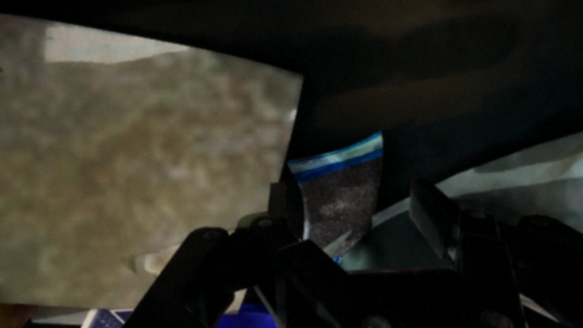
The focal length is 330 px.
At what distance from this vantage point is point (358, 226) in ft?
0.65

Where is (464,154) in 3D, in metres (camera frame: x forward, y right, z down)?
(0.189, 0.099, -0.005)

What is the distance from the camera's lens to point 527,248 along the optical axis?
0.11 metres

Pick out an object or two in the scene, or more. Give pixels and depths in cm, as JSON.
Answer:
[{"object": "snack bar packet", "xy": [329, 214], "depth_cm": 18.9}]

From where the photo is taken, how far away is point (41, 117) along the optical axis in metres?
0.16

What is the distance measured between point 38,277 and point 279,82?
176 mm

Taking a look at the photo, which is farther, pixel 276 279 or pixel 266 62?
pixel 266 62

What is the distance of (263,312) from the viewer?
23.3 cm

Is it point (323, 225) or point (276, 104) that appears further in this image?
point (323, 225)

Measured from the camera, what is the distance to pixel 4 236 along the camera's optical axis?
0.18 metres

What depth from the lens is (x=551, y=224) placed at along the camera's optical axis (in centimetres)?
11.1

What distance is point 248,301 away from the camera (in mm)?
240

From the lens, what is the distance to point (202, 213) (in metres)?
0.19

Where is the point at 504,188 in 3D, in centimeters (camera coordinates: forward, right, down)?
(19.6, 12.7, 1.5)

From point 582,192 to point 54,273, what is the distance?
0.32 metres

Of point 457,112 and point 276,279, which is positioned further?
point 457,112

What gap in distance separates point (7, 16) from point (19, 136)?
0.06m

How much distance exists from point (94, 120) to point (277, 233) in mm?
115
